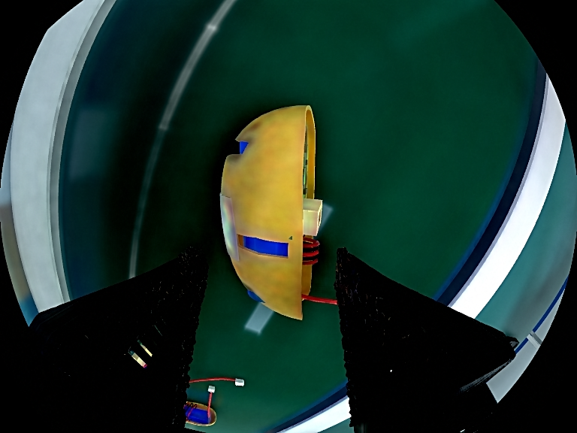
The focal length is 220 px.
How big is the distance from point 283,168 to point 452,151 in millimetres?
95

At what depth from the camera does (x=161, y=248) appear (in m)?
0.109

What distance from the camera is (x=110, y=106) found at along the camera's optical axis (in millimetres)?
81

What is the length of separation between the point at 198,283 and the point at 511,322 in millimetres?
313

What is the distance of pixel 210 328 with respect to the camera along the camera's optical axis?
0.129 meters

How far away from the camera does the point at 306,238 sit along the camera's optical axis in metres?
0.092

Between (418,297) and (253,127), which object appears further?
(253,127)

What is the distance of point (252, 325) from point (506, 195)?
7.54 inches

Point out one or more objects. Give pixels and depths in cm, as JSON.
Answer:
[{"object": "yellow shell", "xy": [275, 273], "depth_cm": 8.0}, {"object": "white rail", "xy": [521, 195], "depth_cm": 8.6}]

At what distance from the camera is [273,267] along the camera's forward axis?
0.080 metres

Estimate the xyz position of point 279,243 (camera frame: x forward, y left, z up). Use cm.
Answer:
(8.2, 0.3, -1.0)

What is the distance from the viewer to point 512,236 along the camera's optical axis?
9.5 cm

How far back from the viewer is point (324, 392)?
0.163m

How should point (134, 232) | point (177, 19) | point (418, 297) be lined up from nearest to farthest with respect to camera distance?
point (418, 297) < point (177, 19) < point (134, 232)

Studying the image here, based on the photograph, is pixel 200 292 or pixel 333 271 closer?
pixel 200 292

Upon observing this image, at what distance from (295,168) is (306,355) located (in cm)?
13.9

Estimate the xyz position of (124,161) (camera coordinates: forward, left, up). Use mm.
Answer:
(92, 87, 29)

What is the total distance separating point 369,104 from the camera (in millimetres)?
85
